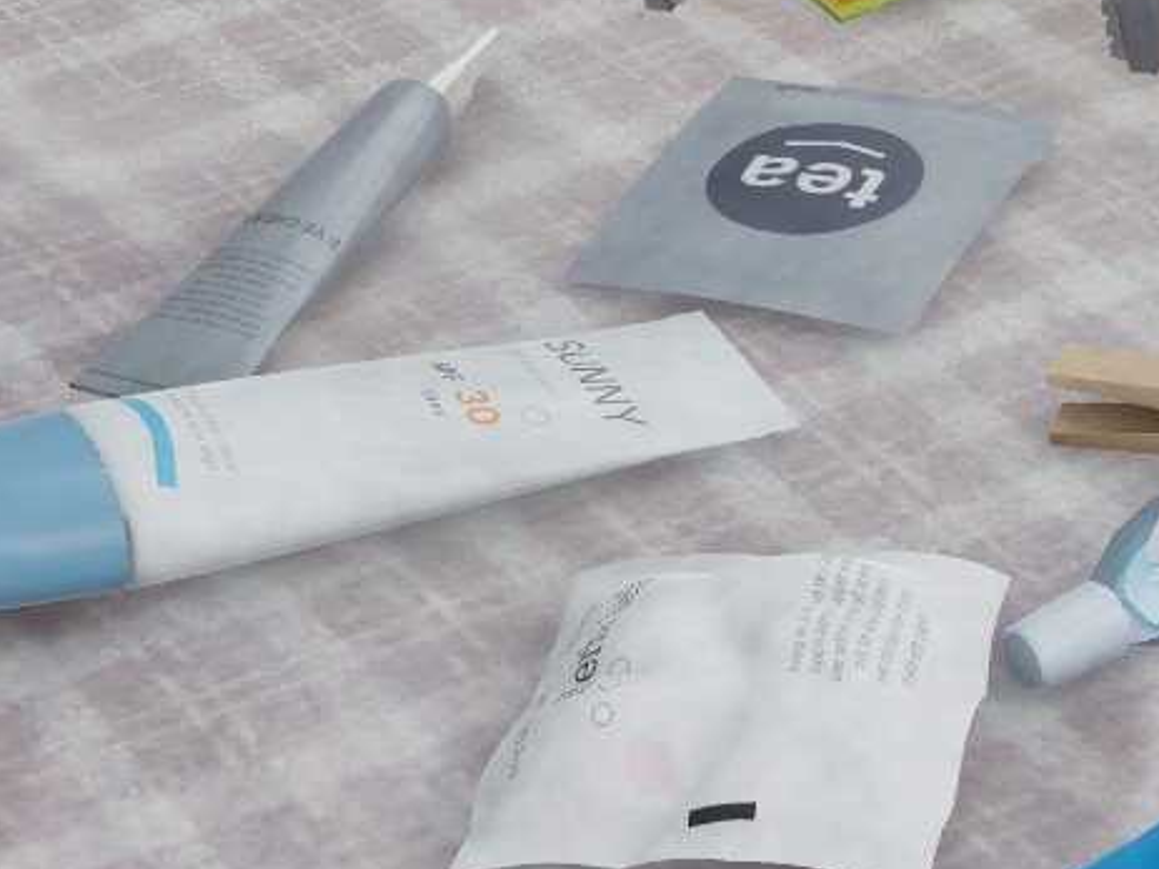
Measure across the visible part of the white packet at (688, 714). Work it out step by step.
Real size ≈ 6.6 cm
Endpoints: (528, 707), (968, 728)
Size in pixels = √((968 − 528)² + (728 − 707)²) = 441 px
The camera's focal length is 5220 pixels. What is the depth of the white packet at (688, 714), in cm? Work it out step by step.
Depth = focal length × real size ÷ size in pixels = 5220 × 6.6 ÷ 441 = 78.1 cm
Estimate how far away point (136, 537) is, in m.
0.83
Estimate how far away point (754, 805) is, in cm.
75.5
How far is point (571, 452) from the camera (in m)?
0.86
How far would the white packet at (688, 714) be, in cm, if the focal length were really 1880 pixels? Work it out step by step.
Depth = focal length × real size ÷ size in pixels = 1880 × 6.6 ÷ 441 = 28.1 cm
